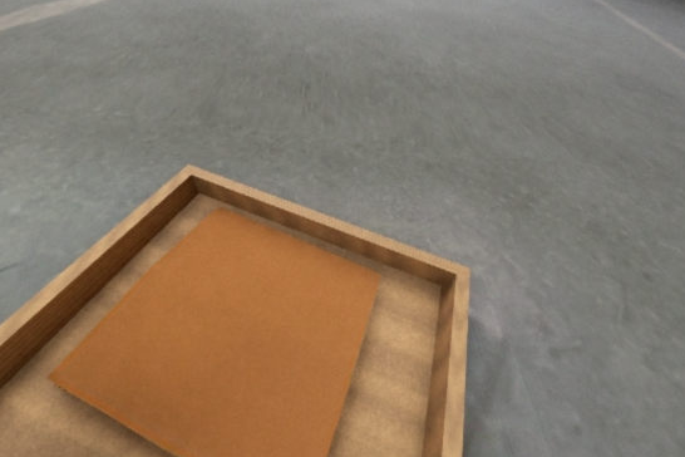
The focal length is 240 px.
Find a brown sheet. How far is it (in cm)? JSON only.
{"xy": [207, 345], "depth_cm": 11.5}
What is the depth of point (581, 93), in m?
0.40
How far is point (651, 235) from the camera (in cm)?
22.1
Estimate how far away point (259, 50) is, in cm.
34.6
